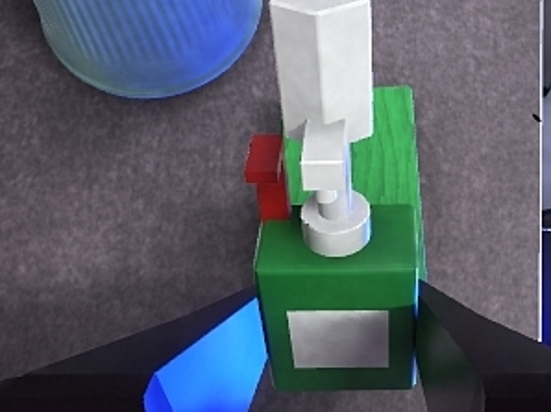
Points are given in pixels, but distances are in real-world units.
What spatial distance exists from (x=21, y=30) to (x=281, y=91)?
0.627ft

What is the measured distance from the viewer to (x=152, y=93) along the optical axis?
0.930 feet

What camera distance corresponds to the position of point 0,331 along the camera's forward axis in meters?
0.271

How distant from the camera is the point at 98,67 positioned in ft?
0.902

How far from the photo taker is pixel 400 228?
6.84 inches

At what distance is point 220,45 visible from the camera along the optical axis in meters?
0.276

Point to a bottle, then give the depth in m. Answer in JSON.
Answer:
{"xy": [315, 254], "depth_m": 0.170}

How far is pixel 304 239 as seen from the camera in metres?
0.174

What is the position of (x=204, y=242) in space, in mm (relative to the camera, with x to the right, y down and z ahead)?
(-25, 13, 273)

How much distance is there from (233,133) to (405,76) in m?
0.070

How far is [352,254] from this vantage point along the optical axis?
6.66 inches

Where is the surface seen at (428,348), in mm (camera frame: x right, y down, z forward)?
(35, 33, 167)

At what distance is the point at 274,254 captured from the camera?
0.172 metres
